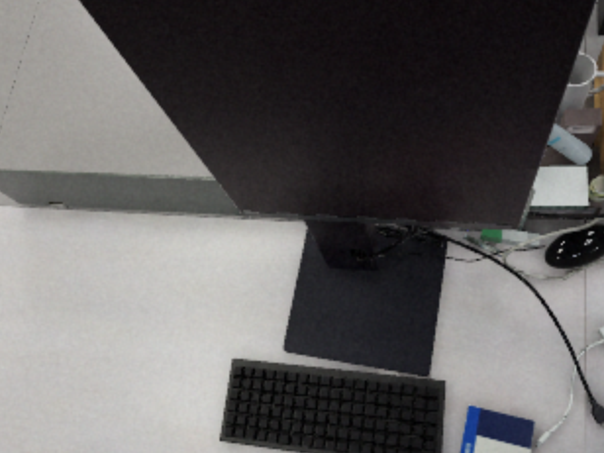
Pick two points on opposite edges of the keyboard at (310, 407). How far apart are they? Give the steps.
Actual span ≈ 35.6 cm
Endpoints: (225, 395), (443, 426)
Span in the image = √((443 − 225)² + (426 − 395)²) = 220 px
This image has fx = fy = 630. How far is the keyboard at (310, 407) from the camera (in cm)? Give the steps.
Distance = focal length × actual span / span in the image = 630 × 35.6 / 220 = 101.9 cm
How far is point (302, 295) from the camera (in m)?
1.113
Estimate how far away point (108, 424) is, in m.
1.129
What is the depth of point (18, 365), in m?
1.209
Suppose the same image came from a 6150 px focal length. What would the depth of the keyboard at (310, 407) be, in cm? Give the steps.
Distance = focal length × actual span / span in the image = 6150 × 35.6 / 220 = 995.2 cm
